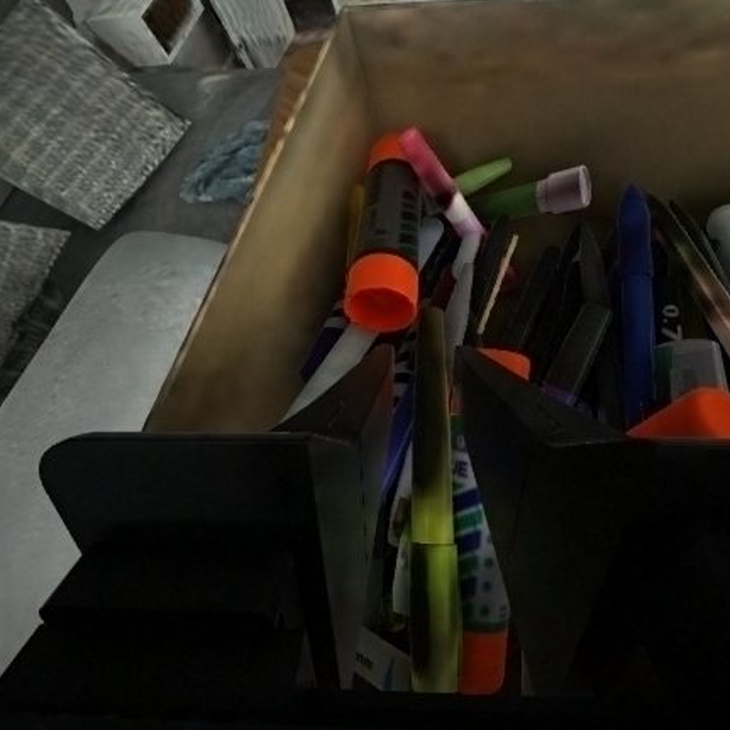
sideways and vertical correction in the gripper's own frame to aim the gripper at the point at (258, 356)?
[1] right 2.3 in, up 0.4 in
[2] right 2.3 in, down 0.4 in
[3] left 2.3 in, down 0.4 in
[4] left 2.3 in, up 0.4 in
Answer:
[3] left 2.3 in, down 0.4 in
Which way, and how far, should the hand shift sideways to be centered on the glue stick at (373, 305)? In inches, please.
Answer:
Left 0.7 in
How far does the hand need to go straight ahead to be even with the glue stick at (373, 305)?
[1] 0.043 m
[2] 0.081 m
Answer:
[1] 0.043 m
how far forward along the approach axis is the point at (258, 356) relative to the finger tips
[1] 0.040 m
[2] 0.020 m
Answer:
[2] 0.020 m
